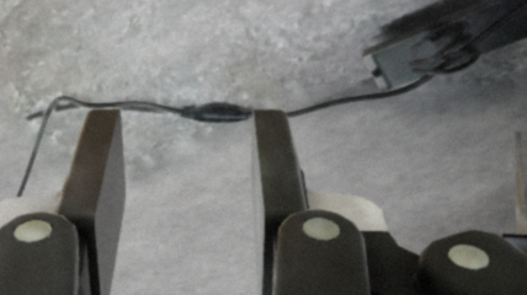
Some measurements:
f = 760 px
Move the end effector until it points at the spot at 520,181 — how far in each direction, sideways and vertical? Measure in centimeters.
Go 21.9 centimeters to the right and 20.7 centimeters down.
Is the spot at 520,181 beyond where the jaws end up after a 10 centimeters advance along their pointing direction? Write 1 for yes and 0 for no.
1
